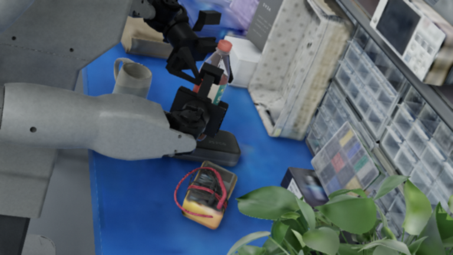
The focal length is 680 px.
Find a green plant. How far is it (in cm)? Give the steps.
Location: (353, 216)
Endpoints: (244, 214), (448, 214)
Size in the image = 448 - 244 = 204 px
True size ~ 31.9 cm
Depth = focal length * true size / size in the image = 680 * 31.9 / 204 = 106.3 cm
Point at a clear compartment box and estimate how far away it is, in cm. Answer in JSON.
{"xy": [343, 169], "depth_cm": 148.9}
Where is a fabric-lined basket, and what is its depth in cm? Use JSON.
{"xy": [291, 54], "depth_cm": 188.5}
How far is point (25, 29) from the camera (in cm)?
123.7
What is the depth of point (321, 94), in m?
1.708
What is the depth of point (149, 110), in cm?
118.8
